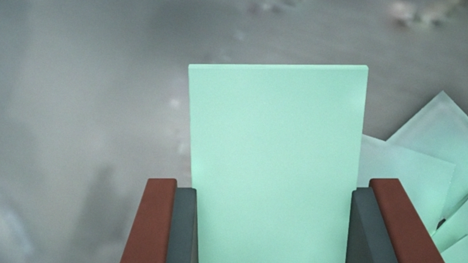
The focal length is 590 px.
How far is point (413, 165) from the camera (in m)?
0.16
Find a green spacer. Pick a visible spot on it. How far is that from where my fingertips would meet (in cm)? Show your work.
Where the fingertips would meet: at (271, 243), depth ≈ 9.1 cm
Green spacer: at (273, 217), depth ≈ 8.8 cm
Forward = object depth - fingertip depth = 8.8 - 9.1 = -0.3 cm
Right of the fingertips ≈ 0.0 cm
Down from the fingertips ≈ -0.4 cm
Total distance = sqrt(forward^2 + right^2 + down^2) = sqrt((-0.3)^2 + 0.0^2 + (-0.4)^2) = 0.5 cm
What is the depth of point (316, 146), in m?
0.08
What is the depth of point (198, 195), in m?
0.09
